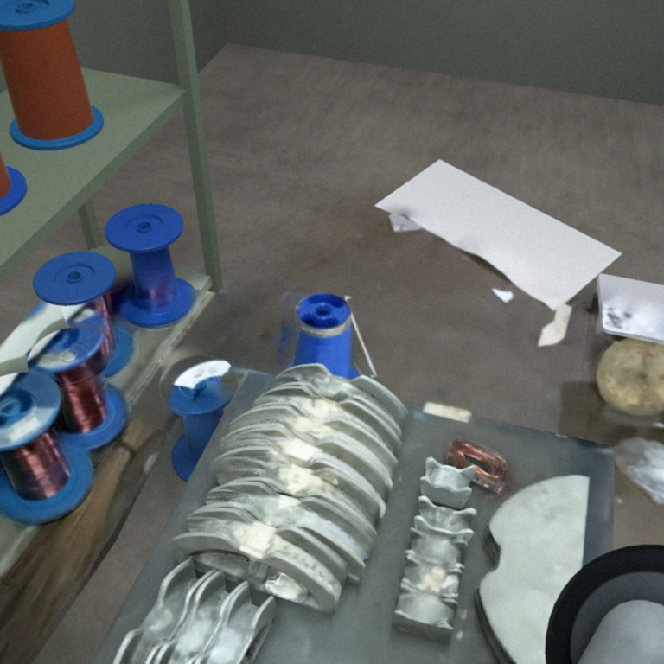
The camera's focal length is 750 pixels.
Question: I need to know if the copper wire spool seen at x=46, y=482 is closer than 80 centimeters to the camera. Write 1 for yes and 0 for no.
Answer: 0

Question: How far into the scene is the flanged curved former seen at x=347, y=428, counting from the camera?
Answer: Approximately 78.1 centimeters.

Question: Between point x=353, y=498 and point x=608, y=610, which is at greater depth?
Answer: point x=353, y=498

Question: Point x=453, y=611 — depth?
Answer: The camera is 69.7 centimeters from point x=453, y=611.

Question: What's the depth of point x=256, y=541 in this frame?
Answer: It's 69.3 centimeters away.

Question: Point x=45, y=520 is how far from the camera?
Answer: It's about 174.6 centimeters away.

